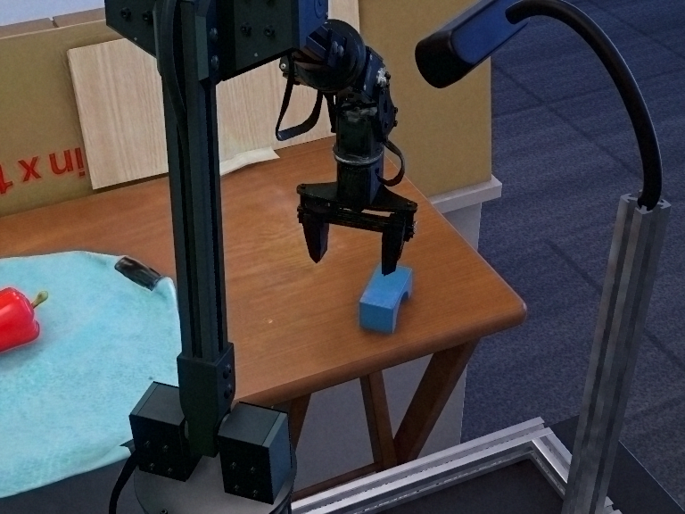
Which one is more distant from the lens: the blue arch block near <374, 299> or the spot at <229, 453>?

blue arch block near <374, 299>

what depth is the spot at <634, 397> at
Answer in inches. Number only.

70.7

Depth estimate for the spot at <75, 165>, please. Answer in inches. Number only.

41.1

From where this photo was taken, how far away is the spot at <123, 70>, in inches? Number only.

40.0

